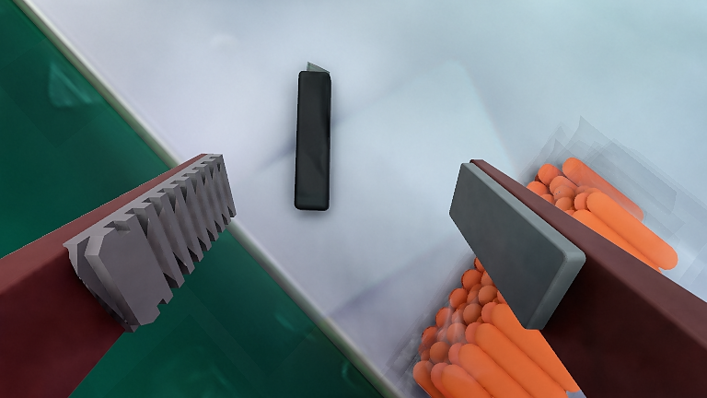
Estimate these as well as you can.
<question>Is the point at (96, 134) at less than 10 cm from the camera? (Y/N)</question>
<answer>N</answer>
<question>At what distance from the camera does the black utility knife at (314, 175) appear? Measure in cm. Answer in a sentence.</question>
<answer>The camera is separated from the black utility knife at (314, 175) by 16.7 cm.</answer>
<question>The point at (133, 152) — depth? Measure in cm. Answer in a sentence.</question>
<answer>In camera coordinates, the point at (133, 152) has a depth of 17.9 cm.</answer>
<question>i need the depth for the point at (211, 317)
Measure in cm. Answer in a sentence.</question>
<answer>In camera coordinates, the point at (211, 317) has a depth of 16.3 cm.</answer>
<question>What's the camera's distance to the point at (144, 320)? Measure in cm. Answer in a sentence.</question>
<answer>The point at (144, 320) sits 4.4 cm from the camera.</answer>
<question>does the point at (316, 397) exceed 7 cm in distance from the camera
(Y/N)</question>
<answer>Y</answer>
<question>Along the viewing direction, how far away is the point at (309, 195)? Measure in cm. Answer in a sentence.</question>
<answer>Along the camera's viewing axis, the point at (309, 195) is 16.6 cm out.</answer>
<question>distance camera the point at (307, 193)
Measure in cm. Answer in a sentence.</question>
<answer>The distance between the lens and the point at (307, 193) is 16.6 cm.</answer>
